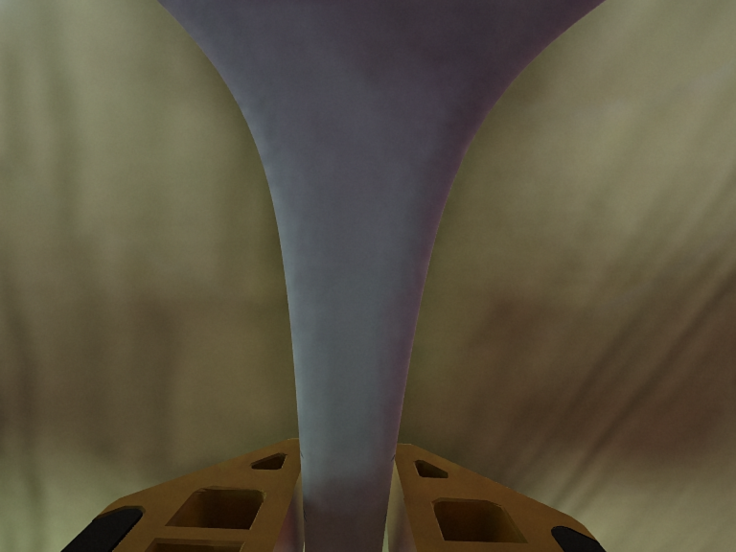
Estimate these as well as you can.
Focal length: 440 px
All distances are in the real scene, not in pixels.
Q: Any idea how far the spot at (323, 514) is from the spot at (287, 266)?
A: 45 mm
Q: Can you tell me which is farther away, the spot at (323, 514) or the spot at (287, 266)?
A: The spot at (323, 514)
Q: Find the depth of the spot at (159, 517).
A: 61 mm
